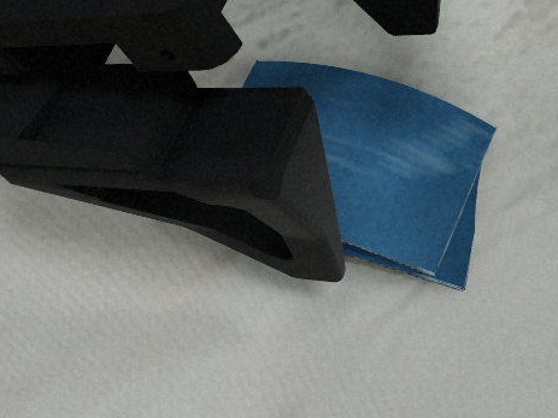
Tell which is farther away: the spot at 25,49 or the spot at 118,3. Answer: The spot at 25,49 sits farther back.
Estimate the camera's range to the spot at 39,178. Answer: About 18.8 cm.
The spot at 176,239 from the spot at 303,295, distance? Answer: My estimate is 3.8 cm.
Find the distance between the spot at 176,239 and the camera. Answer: It's roughly 26.7 cm from the lens.
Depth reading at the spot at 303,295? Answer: Around 25.7 cm.
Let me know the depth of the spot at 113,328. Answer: Its depth is about 25.7 cm.
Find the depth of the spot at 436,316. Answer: About 25.1 cm from the camera.
